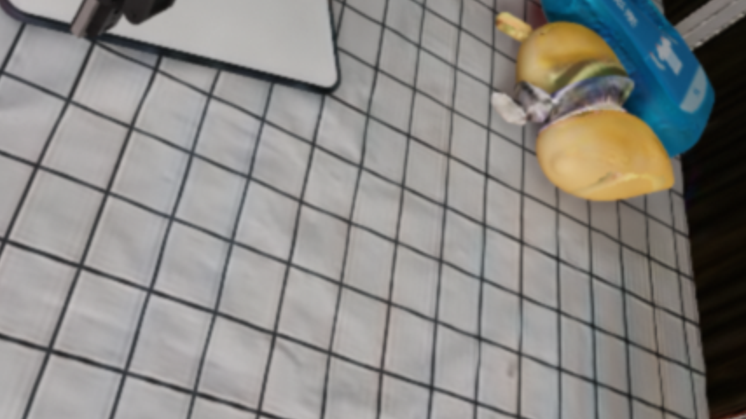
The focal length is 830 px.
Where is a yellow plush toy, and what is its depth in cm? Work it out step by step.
Pixel: (579, 128)
Opposite edges: (501, 12), (641, 193)
Apparent span = √((641 - 501)² + (193 - 12)²) = 229 px
Real span ≈ 19.8 cm
Distance = focal length × real span / apparent span = 830 × 19.8 / 229 = 71.8 cm
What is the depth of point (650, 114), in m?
0.79
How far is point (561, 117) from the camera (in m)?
0.69
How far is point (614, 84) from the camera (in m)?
0.71
